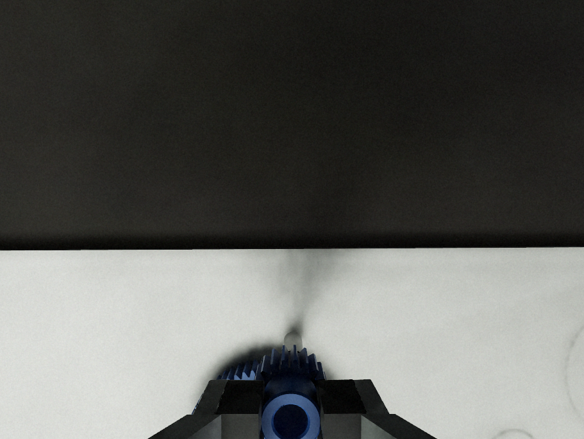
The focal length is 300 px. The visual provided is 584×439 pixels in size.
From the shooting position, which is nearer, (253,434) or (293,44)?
(253,434)

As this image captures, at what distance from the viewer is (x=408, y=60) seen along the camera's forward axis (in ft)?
0.431

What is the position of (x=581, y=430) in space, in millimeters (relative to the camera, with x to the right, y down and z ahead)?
(118, 87, 124)

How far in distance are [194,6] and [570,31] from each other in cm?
16.1

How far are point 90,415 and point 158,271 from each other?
2.57 inches

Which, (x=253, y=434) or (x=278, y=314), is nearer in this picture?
(x=253, y=434)

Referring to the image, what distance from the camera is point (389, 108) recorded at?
13.1cm

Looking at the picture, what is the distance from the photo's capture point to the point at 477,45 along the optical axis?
0.432ft

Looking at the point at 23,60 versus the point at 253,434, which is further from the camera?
the point at 23,60

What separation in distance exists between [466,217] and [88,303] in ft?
0.532

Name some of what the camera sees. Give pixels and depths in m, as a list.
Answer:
- small blue gear [291,421]: 0.081 m

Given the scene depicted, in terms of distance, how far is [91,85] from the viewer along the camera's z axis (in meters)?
0.130

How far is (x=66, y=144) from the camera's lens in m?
0.130

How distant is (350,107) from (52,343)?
0.158 m

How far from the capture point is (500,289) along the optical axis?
0.407 ft

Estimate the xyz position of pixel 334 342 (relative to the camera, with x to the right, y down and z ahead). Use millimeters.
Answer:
(18, 50, 123)

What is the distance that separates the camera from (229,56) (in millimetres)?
131

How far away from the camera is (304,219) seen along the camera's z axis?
0.427ft
